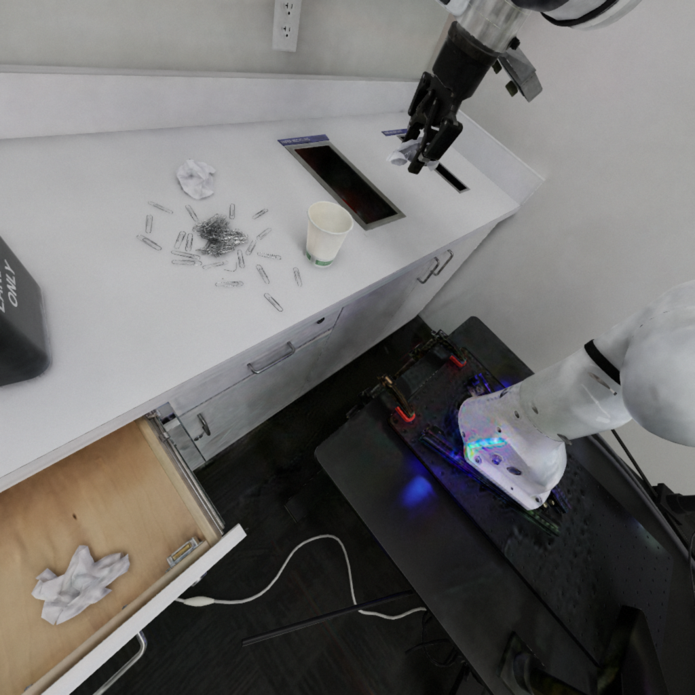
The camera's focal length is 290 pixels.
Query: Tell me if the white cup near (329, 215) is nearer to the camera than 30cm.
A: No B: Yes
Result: A
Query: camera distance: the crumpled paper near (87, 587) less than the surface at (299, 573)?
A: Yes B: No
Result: A
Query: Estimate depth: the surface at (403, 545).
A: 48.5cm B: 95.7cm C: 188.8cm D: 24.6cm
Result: A
